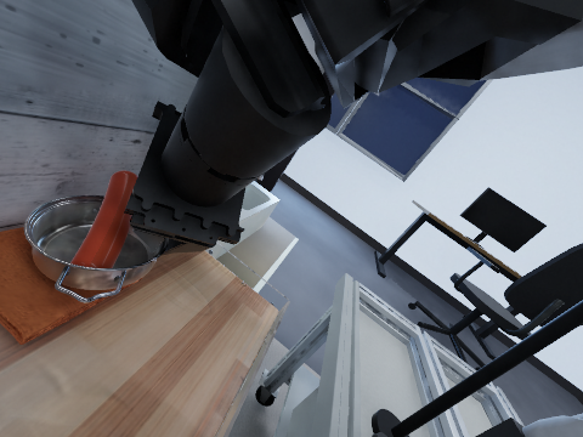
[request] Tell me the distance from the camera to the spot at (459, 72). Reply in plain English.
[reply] Maybe 4.8 in.
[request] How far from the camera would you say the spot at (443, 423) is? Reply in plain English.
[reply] It's about 15.3 in away.
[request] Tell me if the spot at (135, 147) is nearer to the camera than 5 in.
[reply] No
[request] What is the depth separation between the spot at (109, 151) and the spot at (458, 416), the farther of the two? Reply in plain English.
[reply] About 6.7 in.
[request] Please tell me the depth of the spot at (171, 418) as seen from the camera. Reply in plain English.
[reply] The depth is 7.0 in.
